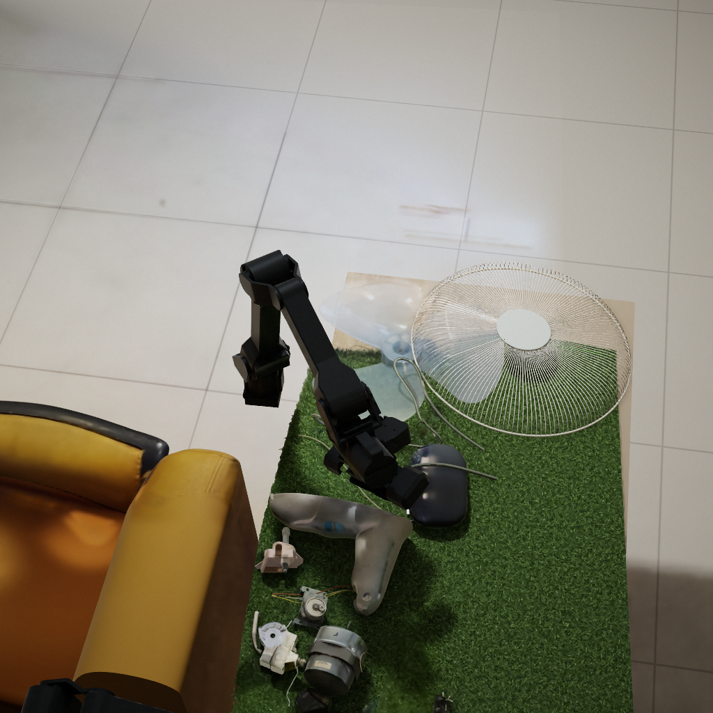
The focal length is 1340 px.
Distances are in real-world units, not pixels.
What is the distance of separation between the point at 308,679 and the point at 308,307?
0.567 m

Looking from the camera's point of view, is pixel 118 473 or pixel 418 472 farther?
pixel 118 473

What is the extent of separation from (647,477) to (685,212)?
0.909 meters

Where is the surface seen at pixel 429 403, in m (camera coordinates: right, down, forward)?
(0.129, 0.083, 2.355)

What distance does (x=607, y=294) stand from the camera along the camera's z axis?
138.99 inches

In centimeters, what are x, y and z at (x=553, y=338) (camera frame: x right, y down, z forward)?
(36.0, -3.2, 243.7)

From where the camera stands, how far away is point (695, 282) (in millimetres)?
3554

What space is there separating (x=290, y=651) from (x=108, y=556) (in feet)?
2.239

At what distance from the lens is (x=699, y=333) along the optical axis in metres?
3.443

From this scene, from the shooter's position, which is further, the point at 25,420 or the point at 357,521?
the point at 25,420

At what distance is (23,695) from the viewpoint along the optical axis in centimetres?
244.9

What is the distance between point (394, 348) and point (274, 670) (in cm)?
66.2

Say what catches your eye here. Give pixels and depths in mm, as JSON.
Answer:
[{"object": "beige plastic housing", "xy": [278, 558], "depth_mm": 2193}, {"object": "grey motor", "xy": [338, 647], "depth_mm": 2026}, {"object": "fan guard grill", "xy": [517, 331], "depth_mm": 2436}, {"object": "white mechanical component", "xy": [275, 659], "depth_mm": 2067}, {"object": "gear mechanism", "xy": [315, 609], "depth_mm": 2121}]

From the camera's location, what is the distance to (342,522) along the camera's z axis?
2166 mm

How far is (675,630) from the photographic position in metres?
2.913

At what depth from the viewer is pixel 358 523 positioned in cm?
216.4

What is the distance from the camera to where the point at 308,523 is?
2.181 m

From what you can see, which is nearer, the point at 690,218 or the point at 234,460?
the point at 234,460
